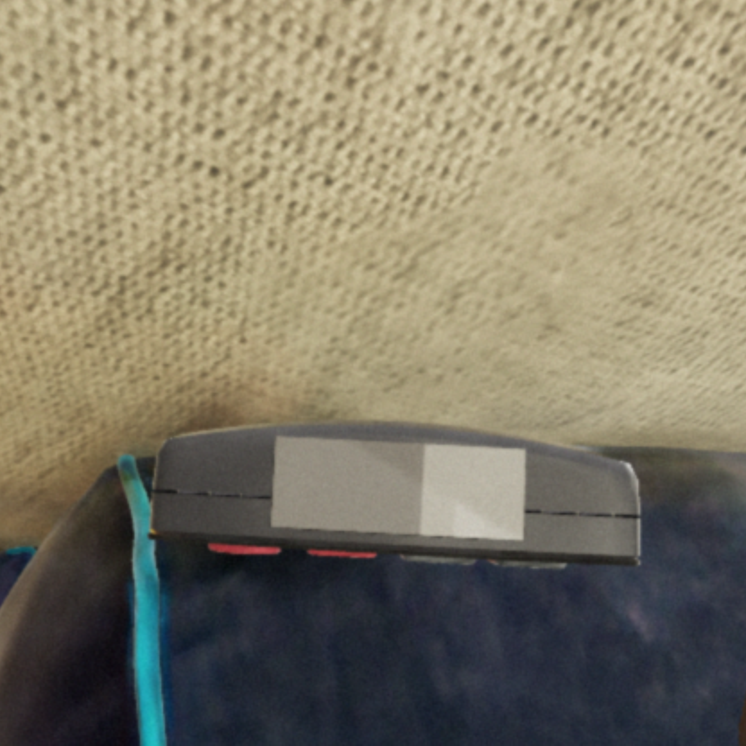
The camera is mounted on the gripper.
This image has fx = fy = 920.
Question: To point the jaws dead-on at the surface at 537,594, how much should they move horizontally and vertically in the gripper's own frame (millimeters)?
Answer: right by 44 millimeters / down by 48 millimeters

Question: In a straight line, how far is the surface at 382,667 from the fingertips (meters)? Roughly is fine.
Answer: roughly 0.07 meters

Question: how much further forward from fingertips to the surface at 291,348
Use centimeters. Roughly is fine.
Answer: roughly 9 centimeters

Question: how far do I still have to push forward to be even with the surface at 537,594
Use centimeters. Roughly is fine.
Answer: roughly 7 centimeters

